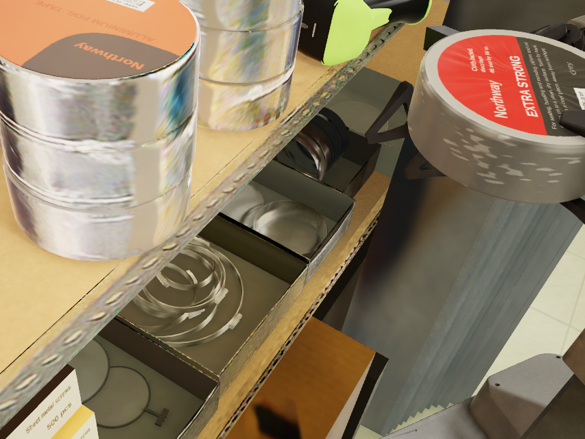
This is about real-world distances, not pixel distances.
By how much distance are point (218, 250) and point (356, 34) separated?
0.582 metres

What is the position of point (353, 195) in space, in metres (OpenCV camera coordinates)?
(0.122, -0.049, 1.294)

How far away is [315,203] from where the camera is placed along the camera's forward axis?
1.242 meters

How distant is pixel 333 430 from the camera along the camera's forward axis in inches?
45.65

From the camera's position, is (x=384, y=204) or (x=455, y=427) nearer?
(x=384, y=204)

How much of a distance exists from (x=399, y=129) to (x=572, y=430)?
562 millimetres

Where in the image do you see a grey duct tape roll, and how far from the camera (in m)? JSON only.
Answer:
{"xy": [509, 135], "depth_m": 0.413}

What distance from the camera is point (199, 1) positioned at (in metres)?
0.496

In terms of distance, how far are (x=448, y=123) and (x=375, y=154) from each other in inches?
34.61

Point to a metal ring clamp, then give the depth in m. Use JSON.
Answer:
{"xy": [209, 302], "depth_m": 1.010}

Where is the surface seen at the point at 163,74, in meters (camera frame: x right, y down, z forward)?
(-0.075, -0.084, 0.374)

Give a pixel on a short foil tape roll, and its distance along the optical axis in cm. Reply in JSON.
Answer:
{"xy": [112, 177], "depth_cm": 40.3}

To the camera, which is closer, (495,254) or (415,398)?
(495,254)

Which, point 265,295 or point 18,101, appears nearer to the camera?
point 18,101

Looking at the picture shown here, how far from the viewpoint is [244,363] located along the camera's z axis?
98.0 cm

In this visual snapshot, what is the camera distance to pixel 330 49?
0.661 metres

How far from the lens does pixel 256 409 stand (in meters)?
1.103

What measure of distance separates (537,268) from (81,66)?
3.948 ft

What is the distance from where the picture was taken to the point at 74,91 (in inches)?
13.97

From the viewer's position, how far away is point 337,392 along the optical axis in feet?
3.768
